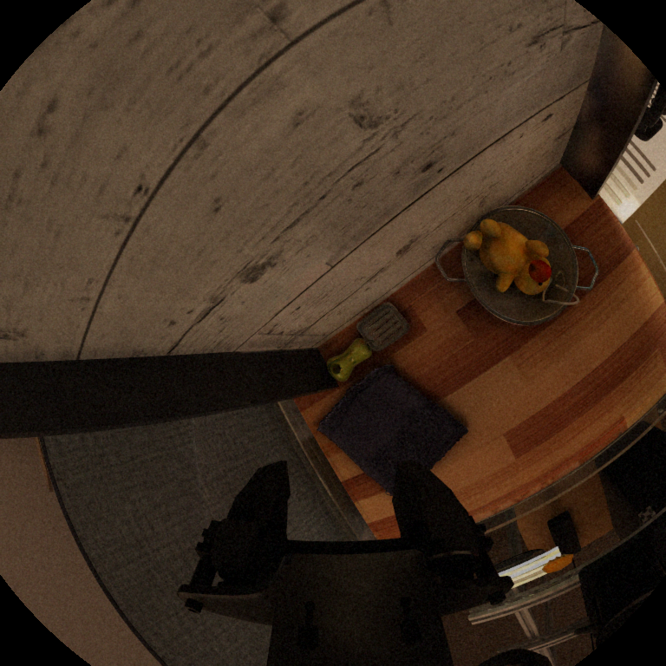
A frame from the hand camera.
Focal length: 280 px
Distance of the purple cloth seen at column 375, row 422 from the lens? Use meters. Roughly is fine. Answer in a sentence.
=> The purple cloth seen at column 375, row 422 sits 0.26 meters from the camera.
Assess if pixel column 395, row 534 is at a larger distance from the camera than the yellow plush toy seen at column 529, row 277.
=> yes
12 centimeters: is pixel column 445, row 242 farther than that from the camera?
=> yes
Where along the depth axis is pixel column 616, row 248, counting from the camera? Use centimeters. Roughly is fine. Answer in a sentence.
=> Looking through the camera, pixel column 616, row 248 is about 16 centimeters away.
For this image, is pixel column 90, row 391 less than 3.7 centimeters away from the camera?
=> no
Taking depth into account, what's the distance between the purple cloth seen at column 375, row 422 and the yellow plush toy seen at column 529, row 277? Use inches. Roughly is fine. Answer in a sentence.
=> The purple cloth seen at column 375, row 422 and the yellow plush toy seen at column 529, row 277 are 7 inches apart.
